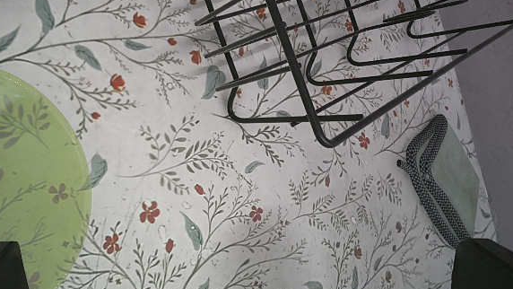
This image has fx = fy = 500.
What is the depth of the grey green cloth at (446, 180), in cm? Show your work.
Real span ≈ 13.7 cm
Edges: (417, 134), (474, 225)
Span in the image = √((474 - 417)² + (225 - 134)²) = 107 px
Distance from the camera = focal length · real span / span in the image = 500 · 13.7 / 107 = 64.0 cm
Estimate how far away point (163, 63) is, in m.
0.38
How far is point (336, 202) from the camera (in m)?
0.48
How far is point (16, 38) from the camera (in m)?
0.31
